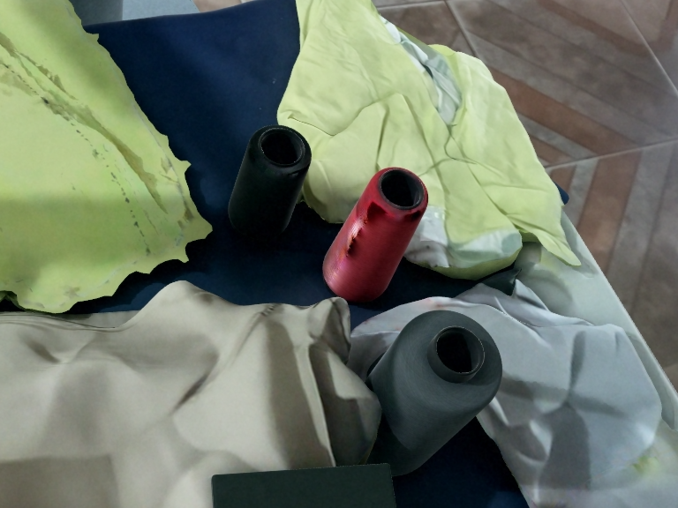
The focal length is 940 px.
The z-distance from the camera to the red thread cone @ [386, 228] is 26.7 inches.
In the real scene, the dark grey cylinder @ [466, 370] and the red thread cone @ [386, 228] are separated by 4.7 inches, point to point.
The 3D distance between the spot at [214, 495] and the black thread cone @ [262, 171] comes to 9.2 inches.
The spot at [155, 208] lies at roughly 29.6 inches from the camera.
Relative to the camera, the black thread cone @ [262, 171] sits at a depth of 26.7 inches.
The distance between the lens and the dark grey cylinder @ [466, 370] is 24.6 inches.
